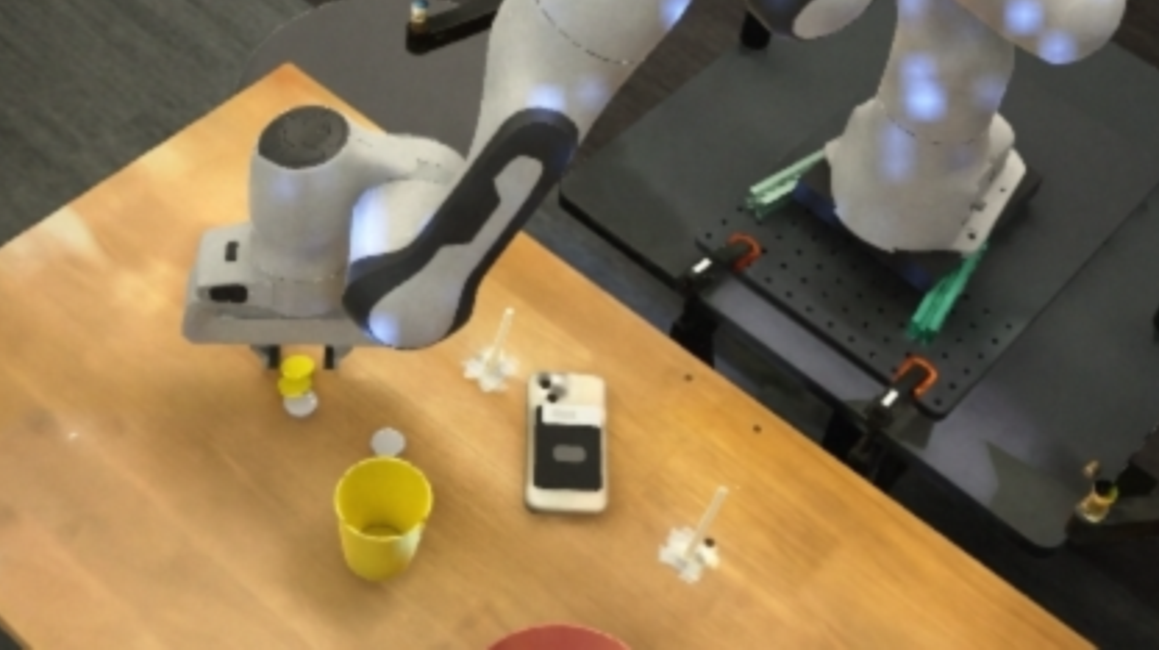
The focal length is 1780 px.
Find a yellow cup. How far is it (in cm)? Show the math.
Pixel: (373, 548)
Edges: (382, 459), (382, 580)
Span in the image = 580 - 459 = 121 px
Physical span: about 9.8 cm
Distance = focal length * physical span / span in the image = 1780 * 9.8 / 121 = 144.2 cm
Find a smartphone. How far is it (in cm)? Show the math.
Pixel: (568, 454)
Edges: (525, 445), (605, 445)
Span in the image = 605 - 525 = 80 px
Physical span: about 7.1 cm
Distance = focal length * physical span / span in the image = 1780 * 7.1 / 80 = 158.0 cm
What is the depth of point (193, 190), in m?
1.730
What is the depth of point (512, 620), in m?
1.459
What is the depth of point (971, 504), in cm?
161.7
